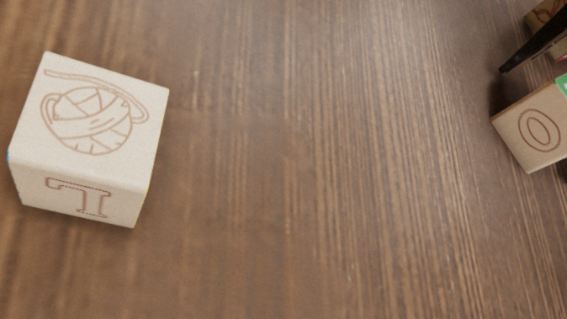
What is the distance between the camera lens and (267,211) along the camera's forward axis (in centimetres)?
13.7

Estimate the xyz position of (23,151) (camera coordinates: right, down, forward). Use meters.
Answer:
(-0.055, -0.002, 0.084)

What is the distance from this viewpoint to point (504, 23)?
0.252 meters

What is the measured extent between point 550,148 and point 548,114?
1.4cm

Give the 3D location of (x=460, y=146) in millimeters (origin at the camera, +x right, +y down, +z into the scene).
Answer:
(74, -4, 193)

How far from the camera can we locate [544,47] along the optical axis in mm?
202

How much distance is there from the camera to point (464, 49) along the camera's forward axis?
0.226 metres

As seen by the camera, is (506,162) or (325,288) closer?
(325,288)

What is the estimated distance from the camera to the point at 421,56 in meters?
0.209

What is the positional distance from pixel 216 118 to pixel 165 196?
3.5cm

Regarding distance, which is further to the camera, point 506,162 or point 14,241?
point 506,162

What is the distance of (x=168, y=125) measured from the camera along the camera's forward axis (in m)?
0.136

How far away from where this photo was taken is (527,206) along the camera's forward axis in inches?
7.64

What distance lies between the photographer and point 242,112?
15.1 cm

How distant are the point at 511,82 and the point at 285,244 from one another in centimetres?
15.9

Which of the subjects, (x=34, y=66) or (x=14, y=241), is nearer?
(x=14, y=241)
